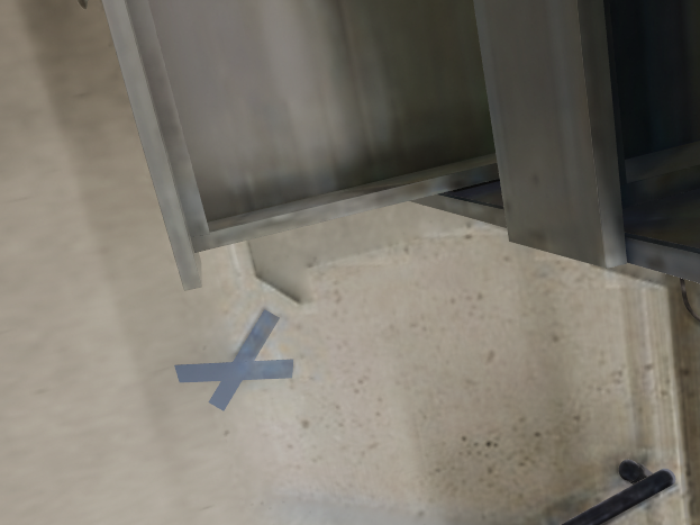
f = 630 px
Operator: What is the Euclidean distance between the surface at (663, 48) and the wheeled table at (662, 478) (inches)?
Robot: approximately 43.2 inches
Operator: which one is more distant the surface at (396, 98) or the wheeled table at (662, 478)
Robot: the wheeled table at (662, 478)
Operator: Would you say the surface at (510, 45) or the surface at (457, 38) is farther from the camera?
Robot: the surface at (457, 38)
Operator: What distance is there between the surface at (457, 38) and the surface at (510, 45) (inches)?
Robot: approximately 11.0 inches
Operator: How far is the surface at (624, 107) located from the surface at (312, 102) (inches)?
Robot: approximately 13.2 inches
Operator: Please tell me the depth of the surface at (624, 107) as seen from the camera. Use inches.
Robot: approximately 21.2 inches
